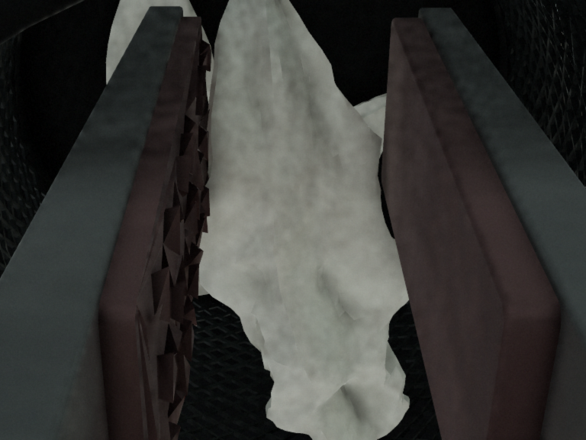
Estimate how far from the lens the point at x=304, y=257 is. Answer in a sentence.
The point at x=304, y=257 is at a depth of 10.3 centimetres.

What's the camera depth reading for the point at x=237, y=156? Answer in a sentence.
In this image, the depth of the point at x=237, y=156 is roughly 9.4 centimetres.

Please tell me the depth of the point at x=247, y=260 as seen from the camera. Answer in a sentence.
The distance from the camera to the point at x=247, y=260 comes out to 10.2 centimetres.

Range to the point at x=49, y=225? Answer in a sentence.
Along the camera's viewing axis, the point at x=49, y=225 is 5.5 centimetres out.

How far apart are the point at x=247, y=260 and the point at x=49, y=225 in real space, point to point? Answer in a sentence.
Going straight from the point at x=247, y=260 to the point at x=49, y=225 covers 4.8 centimetres.

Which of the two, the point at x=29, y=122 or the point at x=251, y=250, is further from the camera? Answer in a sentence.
Given the point at x=29, y=122 and the point at x=251, y=250, the farther one from the lens is the point at x=29, y=122.

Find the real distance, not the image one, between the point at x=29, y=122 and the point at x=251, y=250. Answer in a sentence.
Measured in 3D, the distance from the point at x=29, y=122 to the point at x=251, y=250 is 6.9 centimetres.

